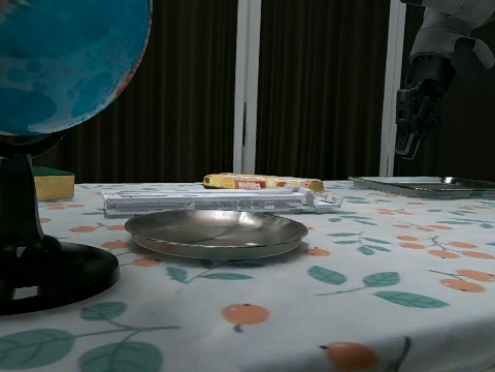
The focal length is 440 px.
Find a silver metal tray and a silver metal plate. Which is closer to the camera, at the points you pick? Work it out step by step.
Silver metal tray: at (435, 187), depth ~ 81.7 cm
Silver metal plate: at (257, 231), depth ~ 37.8 cm
Compare the depths: 37.8 < 81.7
Answer: silver metal plate
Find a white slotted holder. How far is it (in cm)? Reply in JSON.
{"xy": [269, 204], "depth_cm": 48.8}
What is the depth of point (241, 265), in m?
0.290
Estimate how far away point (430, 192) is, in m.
0.669
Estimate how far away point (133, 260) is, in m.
0.291
